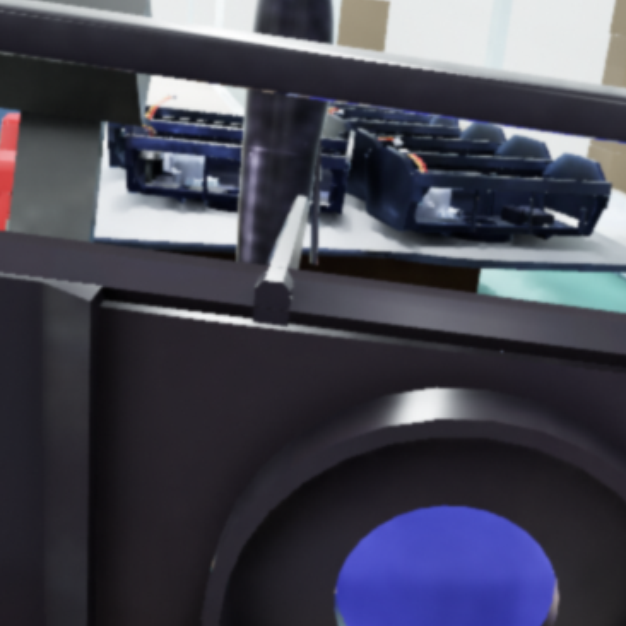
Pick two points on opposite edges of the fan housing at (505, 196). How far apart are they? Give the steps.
Physical size ≈ 20.6 cm
Edge pixels: (364, 192), (608, 200)
Apparent size = sqrt((608 - 364)^2 + (200 - 192)^2) = 244 px
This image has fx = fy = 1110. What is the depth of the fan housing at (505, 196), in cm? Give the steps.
Depth = focal length * physical size / apparent size = 1110 * 20.6 / 244 = 93.7 cm
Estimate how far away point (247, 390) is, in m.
0.128
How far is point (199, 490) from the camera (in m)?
0.134
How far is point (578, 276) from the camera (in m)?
1.603
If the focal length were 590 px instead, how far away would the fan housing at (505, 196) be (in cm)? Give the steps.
Depth = focal length * physical size / apparent size = 590 * 20.6 / 244 = 49.8 cm
